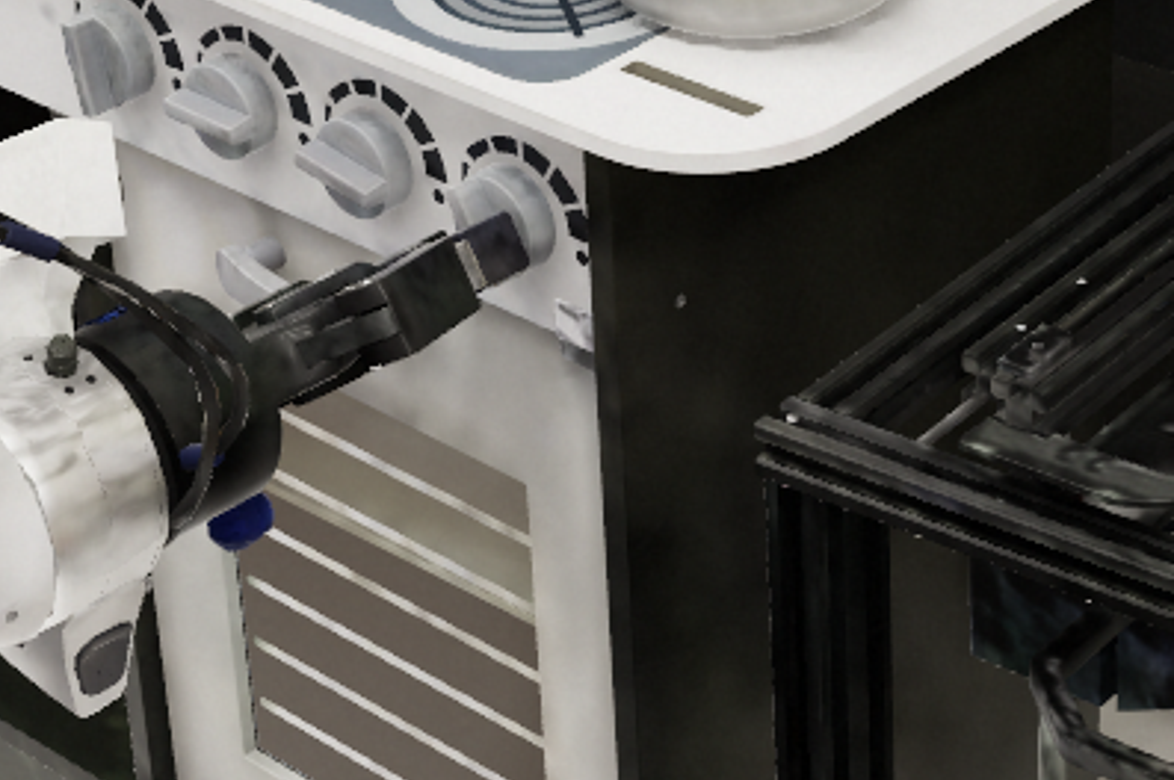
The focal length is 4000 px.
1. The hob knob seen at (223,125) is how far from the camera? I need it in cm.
About 148 cm.
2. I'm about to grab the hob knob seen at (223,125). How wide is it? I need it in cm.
About 4 cm.
